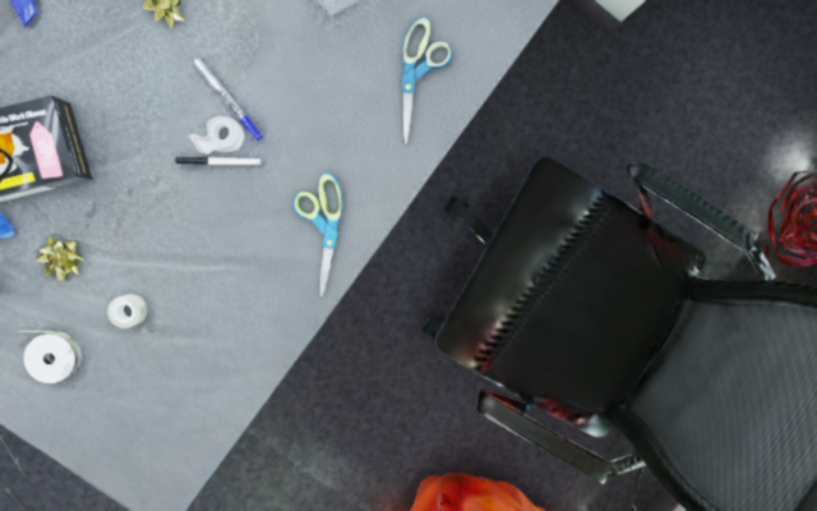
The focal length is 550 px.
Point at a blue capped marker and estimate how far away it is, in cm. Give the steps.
Pixel: (229, 101)
Opposite edges: (195, 59), (242, 117)
Size in the image = √((242 − 195)² + (117 − 59)²) = 75 px
Actual size ≈ 12.1 cm
Depth = focal length × actual size ÷ size in the image = 550 × 12.1 ÷ 75 = 88.7 cm
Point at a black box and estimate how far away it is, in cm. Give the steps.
Pixel: (41, 157)
Opposite edges: (24, 101), (46, 191)
Size in the image = √((46 − 24)² + (191 − 101)²) = 93 px
Actual size ≈ 14.1 cm
Depth = focal length × actual size ÷ size in the image = 550 × 14.1 ÷ 93 = 83.4 cm
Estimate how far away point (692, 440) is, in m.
1.023
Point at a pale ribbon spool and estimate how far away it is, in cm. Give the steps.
Pixel: (41, 372)
Opposite edges: (49, 331), (49, 382)
Size in the image = 382 − 331 = 51 px
Actual size ≈ 8.6 cm
Depth = focal length × actual size ÷ size in the image = 550 × 8.6 ÷ 51 = 92.7 cm
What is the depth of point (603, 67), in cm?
165.9
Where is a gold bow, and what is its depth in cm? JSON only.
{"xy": [56, 251], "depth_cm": 90.4}
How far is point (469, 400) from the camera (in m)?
1.707
